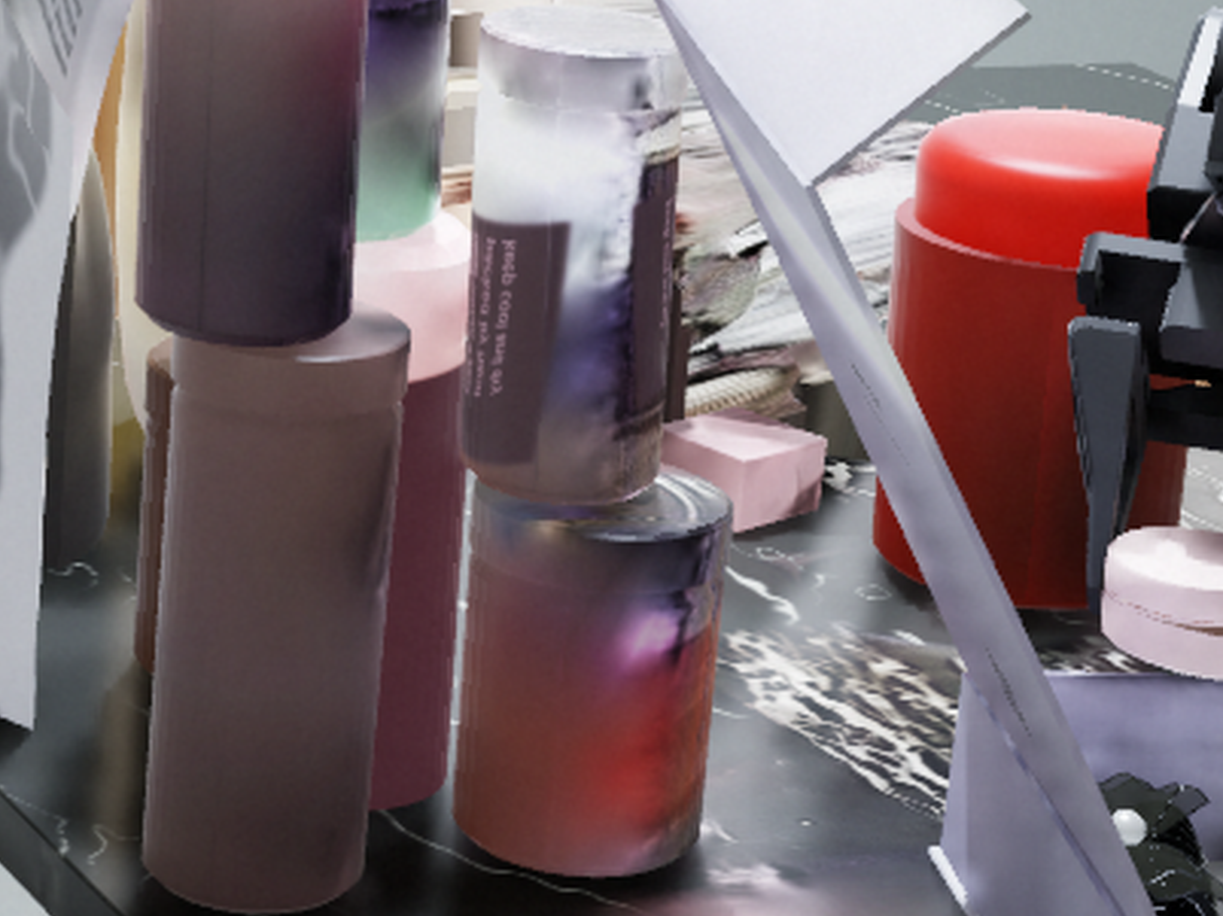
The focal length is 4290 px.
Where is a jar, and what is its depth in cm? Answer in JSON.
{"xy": [235, 561], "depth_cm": 112.2}
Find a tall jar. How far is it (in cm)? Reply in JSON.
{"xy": [546, 217], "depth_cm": 114.8}
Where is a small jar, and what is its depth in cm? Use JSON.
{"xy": [579, 667], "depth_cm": 117.5}
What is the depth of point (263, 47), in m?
1.071
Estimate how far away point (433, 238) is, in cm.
119.2
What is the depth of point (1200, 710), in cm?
122.7
